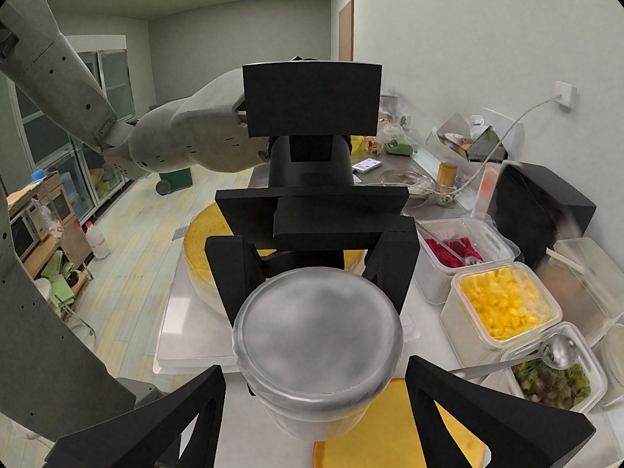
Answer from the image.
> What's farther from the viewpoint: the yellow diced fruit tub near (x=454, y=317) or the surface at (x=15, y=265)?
yellow diced fruit tub near (x=454, y=317)
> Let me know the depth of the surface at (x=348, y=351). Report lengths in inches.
3.1
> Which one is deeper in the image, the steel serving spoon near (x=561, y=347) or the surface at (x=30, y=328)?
steel serving spoon near (x=561, y=347)
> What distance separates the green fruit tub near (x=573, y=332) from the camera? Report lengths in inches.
10.8
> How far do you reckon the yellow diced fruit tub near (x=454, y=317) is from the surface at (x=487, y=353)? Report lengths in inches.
3.7
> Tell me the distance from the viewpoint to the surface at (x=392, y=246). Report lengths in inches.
4.7
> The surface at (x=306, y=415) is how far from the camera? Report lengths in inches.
2.6
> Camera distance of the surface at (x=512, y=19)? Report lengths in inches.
18.5
